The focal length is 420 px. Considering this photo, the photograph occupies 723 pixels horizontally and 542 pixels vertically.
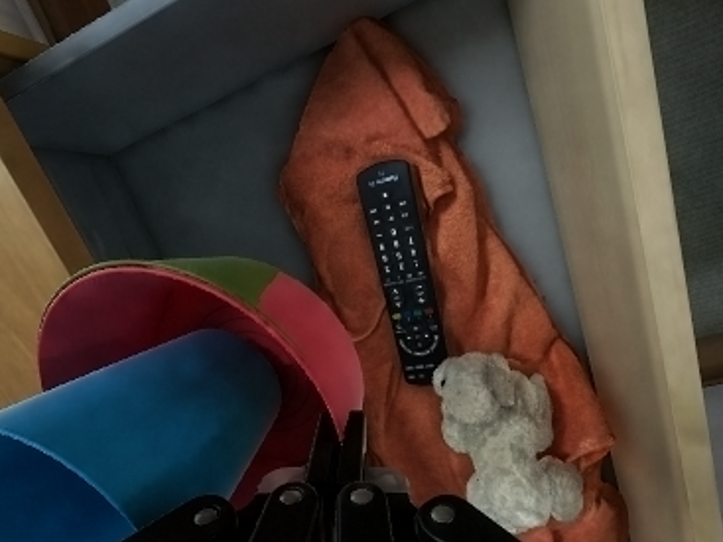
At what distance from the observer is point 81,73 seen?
0.319 m

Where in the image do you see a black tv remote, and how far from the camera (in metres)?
(387, 200), 0.391 metres

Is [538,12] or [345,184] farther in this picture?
[345,184]

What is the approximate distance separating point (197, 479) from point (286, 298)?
61 millimetres

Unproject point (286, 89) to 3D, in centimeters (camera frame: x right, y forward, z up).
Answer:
(-6.6, 43.1, 15.6)

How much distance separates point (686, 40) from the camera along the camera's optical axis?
31.14 inches

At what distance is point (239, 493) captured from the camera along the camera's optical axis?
0.581ft

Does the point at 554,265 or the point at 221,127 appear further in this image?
the point at 221,127

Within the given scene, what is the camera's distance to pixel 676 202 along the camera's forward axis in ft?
2.711

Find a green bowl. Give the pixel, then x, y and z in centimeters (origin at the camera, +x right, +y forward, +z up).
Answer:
(243,280), at (-3.6, 13.4, -0.6)

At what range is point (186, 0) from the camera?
0.946ft

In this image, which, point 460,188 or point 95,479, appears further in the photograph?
point 460,188

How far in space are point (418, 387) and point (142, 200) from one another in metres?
0.350

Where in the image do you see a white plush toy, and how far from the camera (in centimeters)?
[483, 397], 34.0 centimeters

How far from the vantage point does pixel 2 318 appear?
25.7cm

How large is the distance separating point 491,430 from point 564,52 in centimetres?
28.0

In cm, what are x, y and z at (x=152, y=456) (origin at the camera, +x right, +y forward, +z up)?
(-5.5, 10.6, -5.0)

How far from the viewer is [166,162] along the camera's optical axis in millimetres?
464

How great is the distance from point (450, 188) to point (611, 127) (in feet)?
0.522

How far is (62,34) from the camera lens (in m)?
1.029
